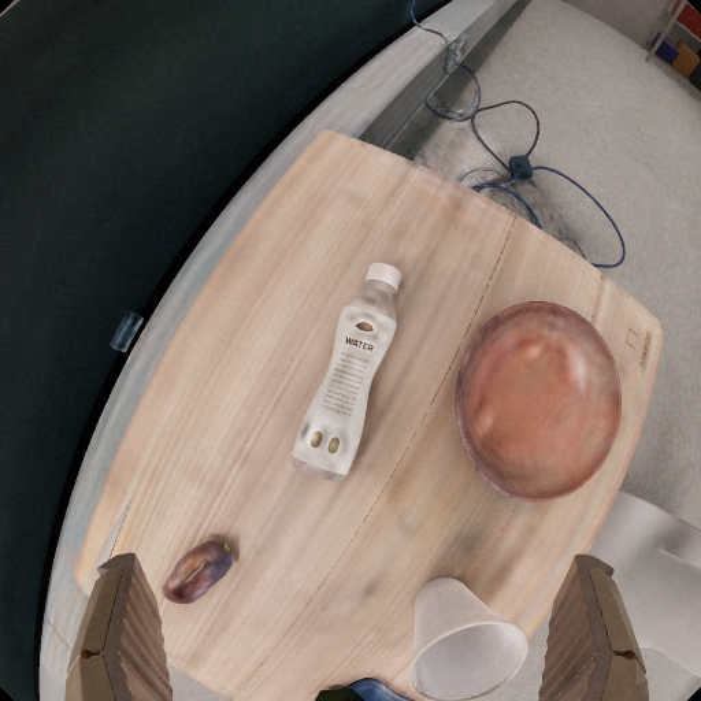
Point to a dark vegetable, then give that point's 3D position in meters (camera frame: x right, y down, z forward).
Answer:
[200,579], at (-0.162, 0.247, 0.277)

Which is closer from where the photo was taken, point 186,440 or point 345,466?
point 345,466

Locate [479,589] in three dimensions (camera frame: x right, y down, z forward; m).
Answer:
(0.151, 0.279, 0.301)

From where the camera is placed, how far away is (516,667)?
0.172 meters

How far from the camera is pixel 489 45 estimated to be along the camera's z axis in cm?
106.3

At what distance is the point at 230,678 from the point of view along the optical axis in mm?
281

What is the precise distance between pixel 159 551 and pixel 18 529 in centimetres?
25.5

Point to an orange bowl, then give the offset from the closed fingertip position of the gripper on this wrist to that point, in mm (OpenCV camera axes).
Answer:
(542, 384), offset (215, -41, 242)

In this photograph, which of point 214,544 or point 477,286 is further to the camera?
point 477,286

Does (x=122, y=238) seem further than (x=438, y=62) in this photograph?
No

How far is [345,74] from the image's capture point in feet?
1.637

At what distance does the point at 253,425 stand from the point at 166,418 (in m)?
0.114

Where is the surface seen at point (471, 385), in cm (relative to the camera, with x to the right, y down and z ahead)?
(12.3, 3.6, 32.4)

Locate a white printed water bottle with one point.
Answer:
(344, 378)

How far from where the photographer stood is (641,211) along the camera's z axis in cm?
87.0

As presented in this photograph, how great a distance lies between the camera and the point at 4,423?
0.229 metres

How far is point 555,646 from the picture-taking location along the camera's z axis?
0.197 ft

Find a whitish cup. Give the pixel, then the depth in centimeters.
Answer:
[459, 653], 22.9 centimeters

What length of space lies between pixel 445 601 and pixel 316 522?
15.9 centimetres

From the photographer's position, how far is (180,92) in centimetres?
26.0

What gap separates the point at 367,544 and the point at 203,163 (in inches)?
19.98
